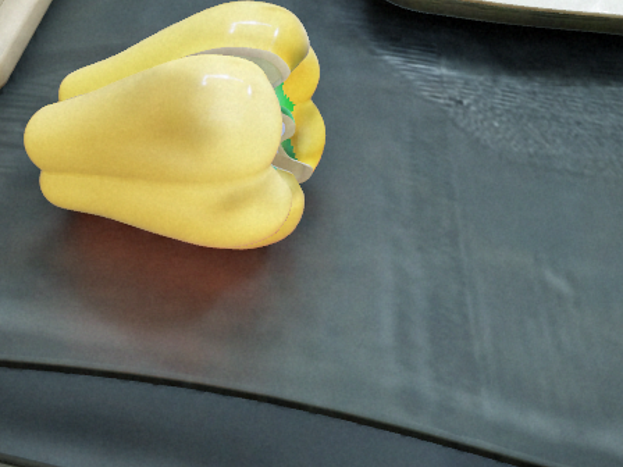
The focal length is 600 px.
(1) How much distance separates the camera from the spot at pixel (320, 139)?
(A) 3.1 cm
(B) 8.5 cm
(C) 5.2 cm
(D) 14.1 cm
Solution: D
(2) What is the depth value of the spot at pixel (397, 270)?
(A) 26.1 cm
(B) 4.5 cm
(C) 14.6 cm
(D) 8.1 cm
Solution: C
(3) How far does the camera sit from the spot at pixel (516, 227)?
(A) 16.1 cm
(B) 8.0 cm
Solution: A
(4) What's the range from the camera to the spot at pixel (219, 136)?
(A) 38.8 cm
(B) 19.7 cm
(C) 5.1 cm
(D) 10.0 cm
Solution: D
